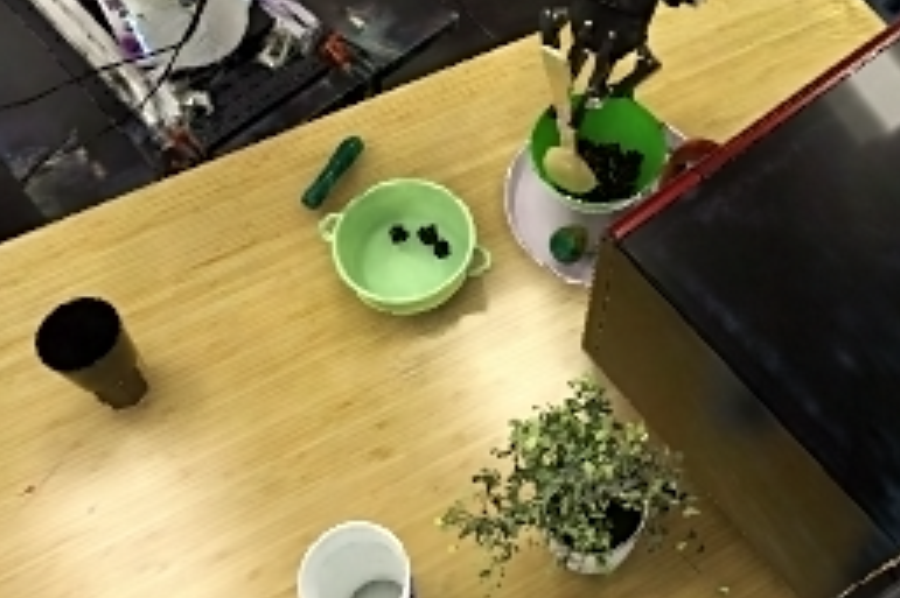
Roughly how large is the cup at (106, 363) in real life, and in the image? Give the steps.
Physical size: about 13.1 cm
Edges: (52, 309), (141, 398)
Size in the image = sqrt((141 - 52)^2 + (398 - 309)^2) = 126 px
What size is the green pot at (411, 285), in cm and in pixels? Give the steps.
Physical size: about 15.6 cm
Edges: (346, 284), (465, 205)
Size in the image = sqrt((465 - 346)^2 + (284 - 205)^2) = 143 px
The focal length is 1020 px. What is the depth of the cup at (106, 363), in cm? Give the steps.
Distance from the camera = focal length * physical size / size in the image = 1020 * 13.1 / 126 = 106.0 cm
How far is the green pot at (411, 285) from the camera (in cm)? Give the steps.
Distance from the camera = focal length * physical size / size in the image = 1020 * 15.6 / 143 = 111.3 cm
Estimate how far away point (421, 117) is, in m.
1.27
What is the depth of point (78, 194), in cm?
128.9
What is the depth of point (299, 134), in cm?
125.1
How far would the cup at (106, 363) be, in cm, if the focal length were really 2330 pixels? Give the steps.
Distance from the camera = focal length * physical size / size in the image = 2330 * 13.1 / 126 = 242.2 cm
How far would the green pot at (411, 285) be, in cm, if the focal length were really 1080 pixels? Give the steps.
Distance from the camera = focal length * physical size / size in the image = 1080 * 15.6 / 143 = 117.8 cm
